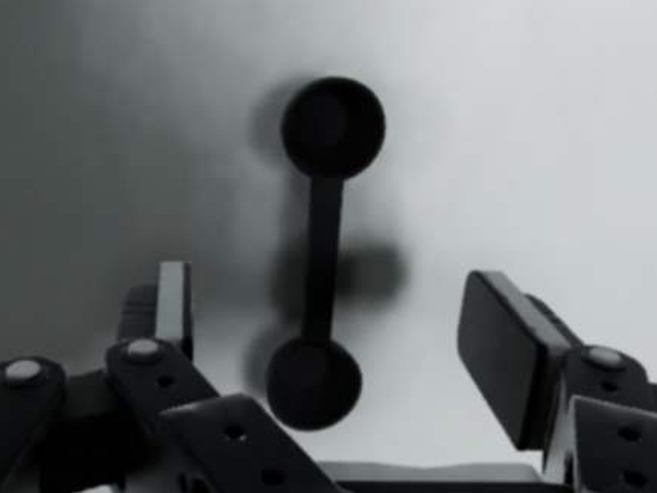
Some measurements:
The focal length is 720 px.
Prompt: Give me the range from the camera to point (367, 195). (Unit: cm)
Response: 18.2cm.

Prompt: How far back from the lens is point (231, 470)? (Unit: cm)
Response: 8.2cm.

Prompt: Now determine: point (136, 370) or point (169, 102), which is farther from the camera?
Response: Point (169, 102).

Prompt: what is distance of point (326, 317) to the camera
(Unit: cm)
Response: 17.7cm.

